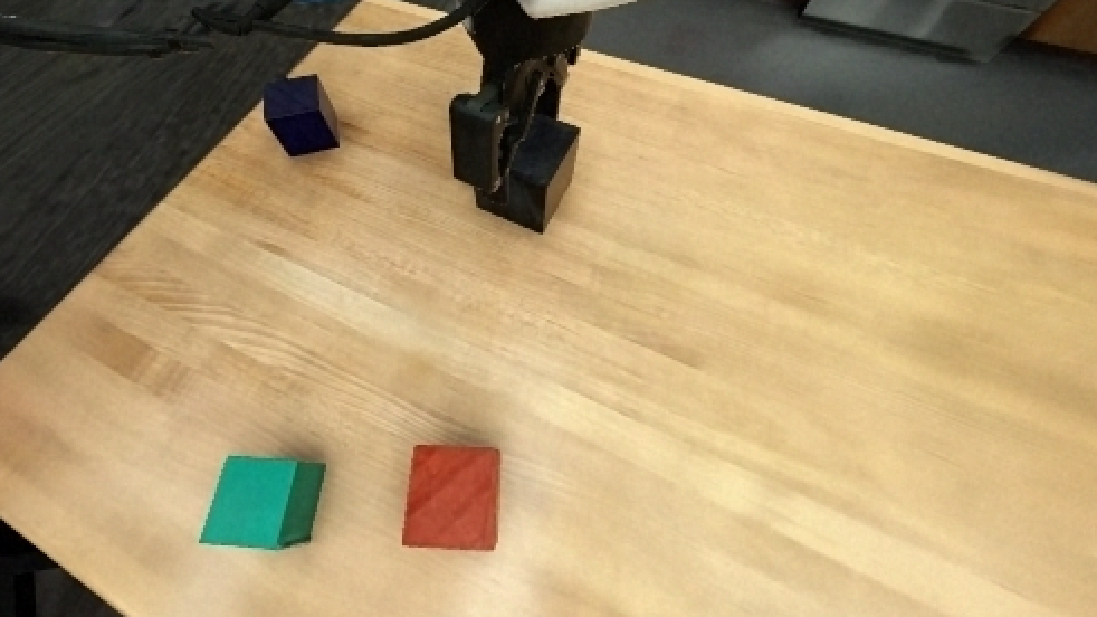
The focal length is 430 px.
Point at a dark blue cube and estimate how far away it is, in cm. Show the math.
Position in the image: (307, 124)
Edges: (292, 78), (307, 153)
Apparent size = √((307 − 292)² + (153 − 78)²) = 76 px
Physical size ≈ 7.0 cm
Depth = focal length × physical size / apparent size = 430 × 7.0 / 76 = 39.6 cm
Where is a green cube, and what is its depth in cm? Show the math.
Position in the image: (253, 488)
Edges: (214, 498), (317, 508)
Apparent size = √((317 − 214)² + (508 − 498)²) = 103 px
Physical size ≈ 5.9 cm
Depth = focal length × physical size / apparent size = 430 × 5.9 / 103 = 24.6 cm
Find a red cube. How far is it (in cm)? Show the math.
Position in the image: (465, 488)
Edges: (406, 495), (500, 500)
Apparent size = √((500 − 406)² + (500 − 495)²) = 94 px
Physical size ≈ 5.2 cm
Depth = focal length × physical size / apparent size = 430 × 5.2 / 94 = 23.8 cm
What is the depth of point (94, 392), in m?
0.32
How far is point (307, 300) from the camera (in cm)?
35.1
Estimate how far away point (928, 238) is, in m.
0.36
